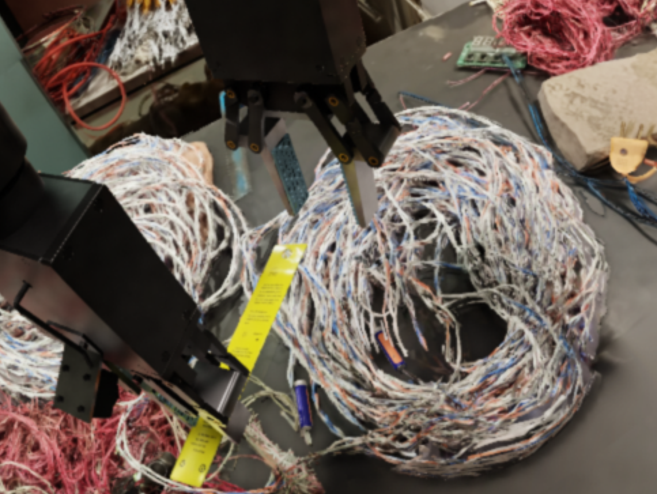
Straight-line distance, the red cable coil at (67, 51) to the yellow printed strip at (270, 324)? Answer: 85.9 cm
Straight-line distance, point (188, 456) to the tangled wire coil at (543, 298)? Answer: 28.0 cm
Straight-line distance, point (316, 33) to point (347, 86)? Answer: 4.2 cm
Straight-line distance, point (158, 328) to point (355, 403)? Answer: 23.5 cm
